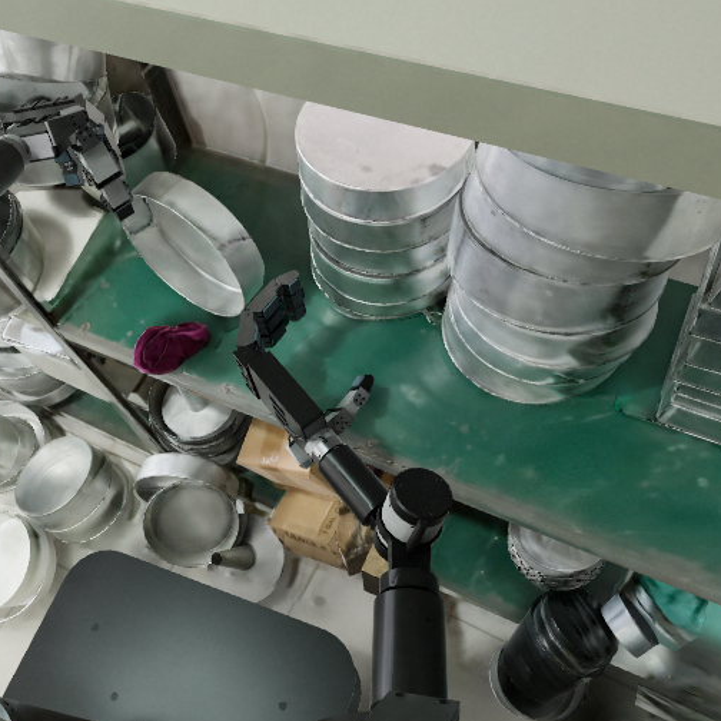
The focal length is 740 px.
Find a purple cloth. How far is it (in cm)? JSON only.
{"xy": [166, 355], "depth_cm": 115.3}
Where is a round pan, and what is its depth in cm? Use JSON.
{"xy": [489, 281], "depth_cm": 89.3}
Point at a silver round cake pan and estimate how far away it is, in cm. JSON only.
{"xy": [176, 225], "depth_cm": 116.1}
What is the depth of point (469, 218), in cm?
89.3
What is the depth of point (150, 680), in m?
1.261
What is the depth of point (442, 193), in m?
0.946
